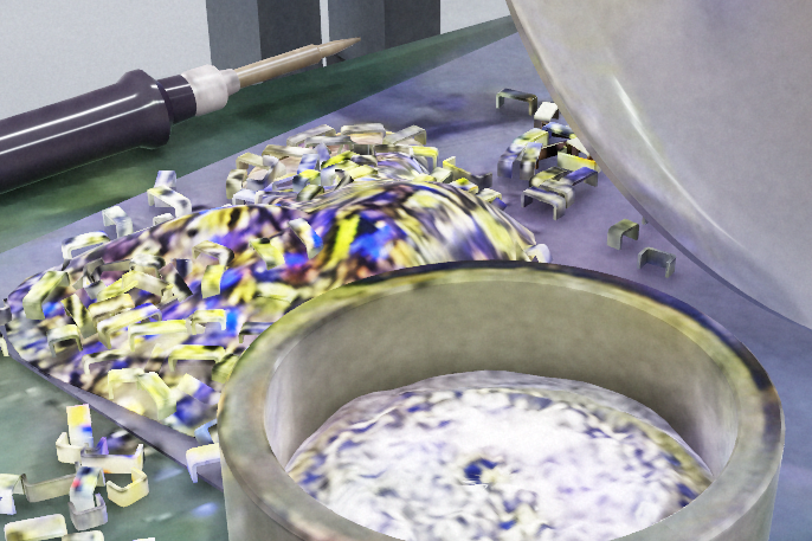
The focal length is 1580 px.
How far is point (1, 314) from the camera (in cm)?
38.1
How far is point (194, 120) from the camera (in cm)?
48.2
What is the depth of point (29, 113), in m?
0.439
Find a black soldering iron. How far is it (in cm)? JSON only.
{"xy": [103, 111], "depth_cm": 44.5}
